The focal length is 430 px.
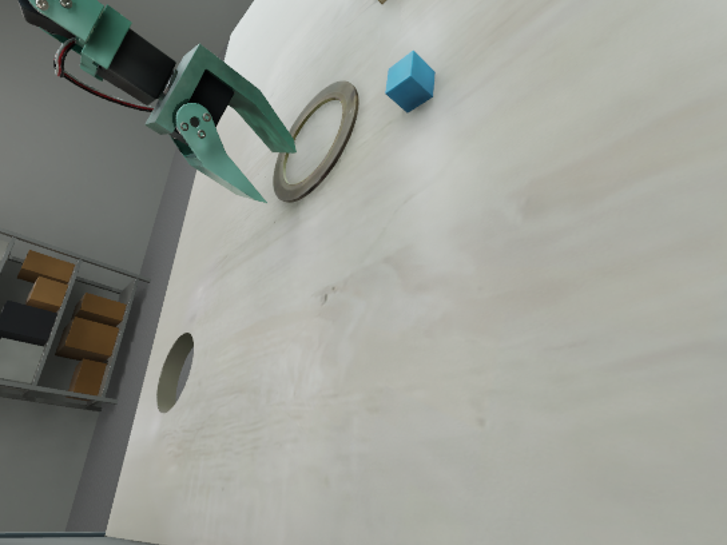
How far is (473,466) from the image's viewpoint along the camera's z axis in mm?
151

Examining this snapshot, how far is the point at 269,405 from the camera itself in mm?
259

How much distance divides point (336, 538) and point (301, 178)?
24.9cm

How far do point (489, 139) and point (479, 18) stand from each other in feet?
0.29

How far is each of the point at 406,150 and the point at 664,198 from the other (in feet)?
0.46

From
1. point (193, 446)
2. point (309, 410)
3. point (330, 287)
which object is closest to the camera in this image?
point (309, 410)

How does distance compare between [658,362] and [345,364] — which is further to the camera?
[345,364]

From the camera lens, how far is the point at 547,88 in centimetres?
19.1

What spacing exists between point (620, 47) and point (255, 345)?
0.835ft

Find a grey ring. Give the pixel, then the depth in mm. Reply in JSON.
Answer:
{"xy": [341, 139], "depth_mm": 306}

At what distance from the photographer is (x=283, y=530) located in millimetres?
209

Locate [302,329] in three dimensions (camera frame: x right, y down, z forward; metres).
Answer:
(-0.038, 0.035, 0.262)

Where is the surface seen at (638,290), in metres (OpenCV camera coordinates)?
(0.084, 0.006, 0.134)

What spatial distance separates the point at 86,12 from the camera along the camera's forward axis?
210mm

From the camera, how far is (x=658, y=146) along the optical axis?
147 mm

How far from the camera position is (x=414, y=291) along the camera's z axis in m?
0.20

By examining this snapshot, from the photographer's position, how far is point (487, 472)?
14.6 centimetres

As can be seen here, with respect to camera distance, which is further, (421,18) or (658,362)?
(421,18)

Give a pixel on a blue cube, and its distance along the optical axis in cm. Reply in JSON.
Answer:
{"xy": [400, 84], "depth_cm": 24.3}
